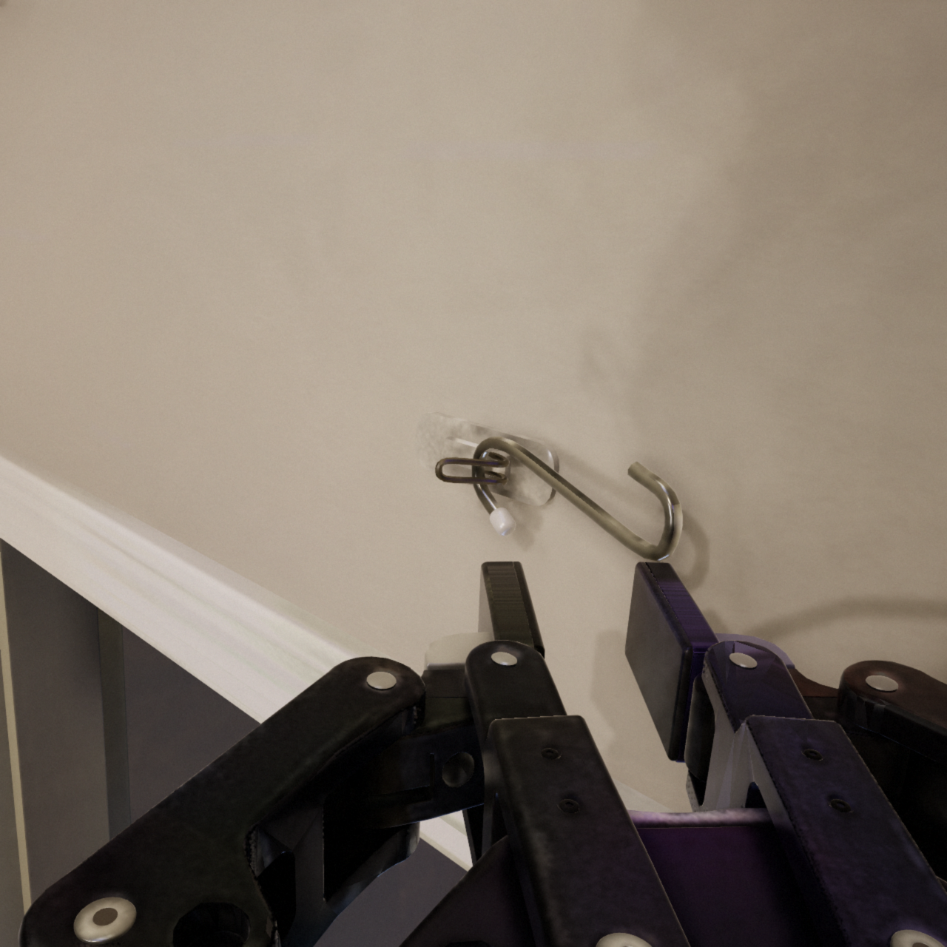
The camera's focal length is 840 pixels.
In the pointing direction, the distance still to close between the jaws and the surface at (x=531, y=405) is 7 centimeters.
Aligning the TCP with the surface at (x=918, y=17) requires a shift to the right.
For the jaws to reach the surface at (x=768, y=402), they need to travel 5 centimeters right, 4 centimeters up and 2 centimeters forward.
Right now, the metal hook at (x=566, y=489) is 4 centimeters from the gripper tips.
